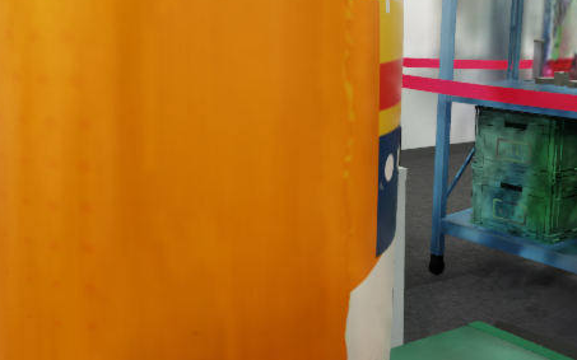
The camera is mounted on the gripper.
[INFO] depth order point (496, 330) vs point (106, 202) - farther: Point (496, 330).
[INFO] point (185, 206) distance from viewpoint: 94 mm.
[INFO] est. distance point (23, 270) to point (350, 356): 42 mm.
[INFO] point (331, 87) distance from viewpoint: 98 mm.
